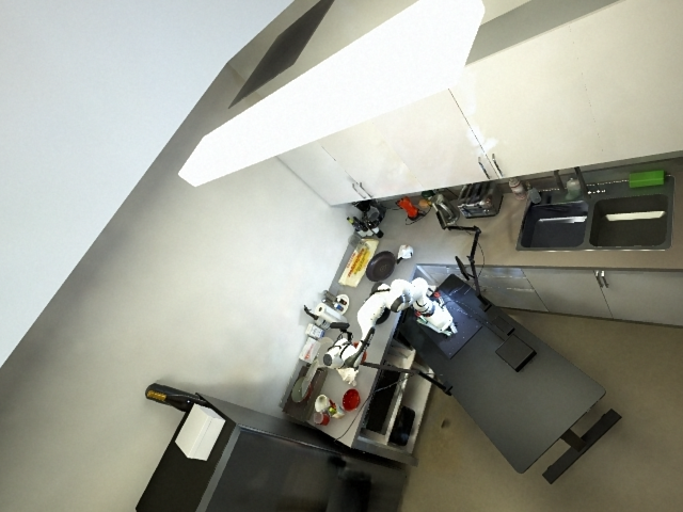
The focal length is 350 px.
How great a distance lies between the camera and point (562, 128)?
1674 mm

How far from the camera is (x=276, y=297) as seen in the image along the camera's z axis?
2.936 m

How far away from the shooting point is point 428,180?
7.964ft

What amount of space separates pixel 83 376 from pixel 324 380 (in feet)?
5.361

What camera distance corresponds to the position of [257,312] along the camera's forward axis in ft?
9.234

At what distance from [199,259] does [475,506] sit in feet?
8.891

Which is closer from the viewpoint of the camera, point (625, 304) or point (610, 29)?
point (610, 29)

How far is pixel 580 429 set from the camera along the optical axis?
237.6cm

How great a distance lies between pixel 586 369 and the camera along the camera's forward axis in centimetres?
252.8

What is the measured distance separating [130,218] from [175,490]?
1661 mm

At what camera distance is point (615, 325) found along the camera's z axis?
2.551 m

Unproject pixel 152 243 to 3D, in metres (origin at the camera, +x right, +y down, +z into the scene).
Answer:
(-1.240, -0.081, 2.295)

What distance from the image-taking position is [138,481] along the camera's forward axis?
2245 mm

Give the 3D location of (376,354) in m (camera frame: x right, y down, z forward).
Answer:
(0.270, 0.764, 2.680)

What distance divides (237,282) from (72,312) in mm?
1012

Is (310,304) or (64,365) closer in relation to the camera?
(64,365)

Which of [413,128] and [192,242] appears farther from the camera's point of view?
[192,242]
